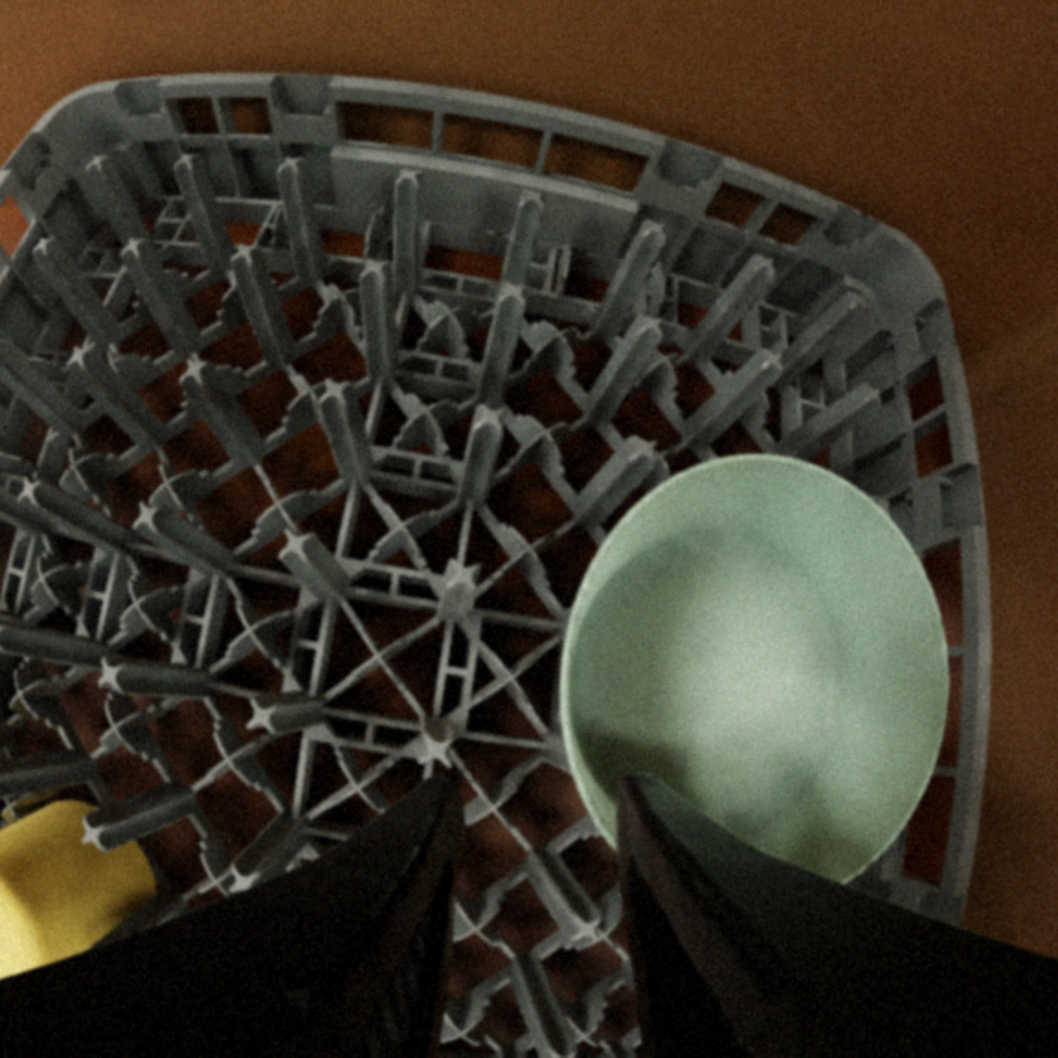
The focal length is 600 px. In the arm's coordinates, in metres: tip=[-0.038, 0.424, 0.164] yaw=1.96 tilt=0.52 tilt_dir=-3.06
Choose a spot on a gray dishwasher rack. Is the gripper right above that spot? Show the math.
Gray dishwasher rack: at (81, 149)
Going straight down, the gripper lands at: (465, 731)
Error right in the image ≈ -0.238 m
Error up in the image ≈ 0.285 m
Image right, in the arm's axes = (cos(yaw), sin(yaw)) = (cos(1.96), sin(1.96)) = (-0.379, 0.925)
Image up, in the arm's axes = (-sin(yaw), cos(yaw)) = (-0.925, -0.379)
Move = error right × image right + error up × image up = -0.238 × (-0.379, 0.925) + 0.285 × (-0.925, -0.379) = (-0.173, -0.328) m
New position = tip + move = (-0.038, 0.424) + (-0.173, -0.328) = (-0.211, 0.096) m
Length of the move = √((-0.173)² + (-0.328)²) = 0.371 m
Lined up (within 0.02 m)? 0.371 ≥ 0.02, so no
